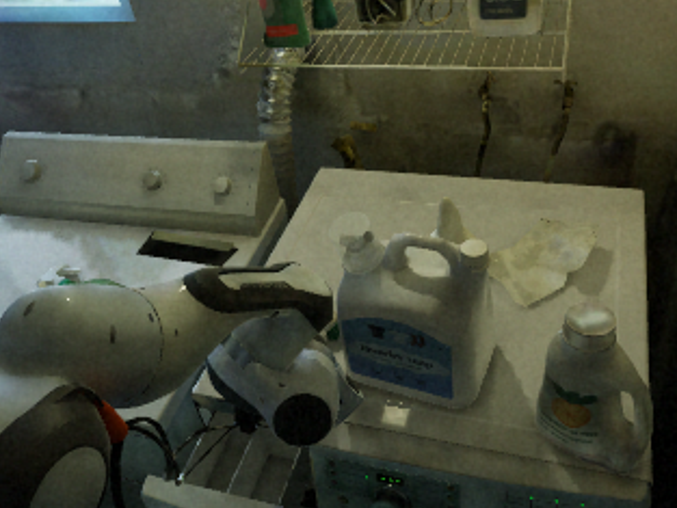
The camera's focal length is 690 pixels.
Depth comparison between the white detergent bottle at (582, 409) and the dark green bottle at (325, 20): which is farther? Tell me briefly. It's the dark green bottle.
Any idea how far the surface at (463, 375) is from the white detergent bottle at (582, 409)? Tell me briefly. Best guess: 0.6 feet.
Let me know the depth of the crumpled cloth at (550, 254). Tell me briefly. Roughly 4.0 feet from the viewpoint.
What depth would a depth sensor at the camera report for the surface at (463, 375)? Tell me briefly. I'd estimate 3.2 feet.
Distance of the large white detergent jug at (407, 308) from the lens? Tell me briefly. About 3.1 feet from the camera.
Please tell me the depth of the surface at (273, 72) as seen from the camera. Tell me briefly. Depth: 5.2 feet.
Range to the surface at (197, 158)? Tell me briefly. Approximately 5.2 feet.
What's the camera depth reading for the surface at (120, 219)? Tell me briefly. Around 5.4 feet.
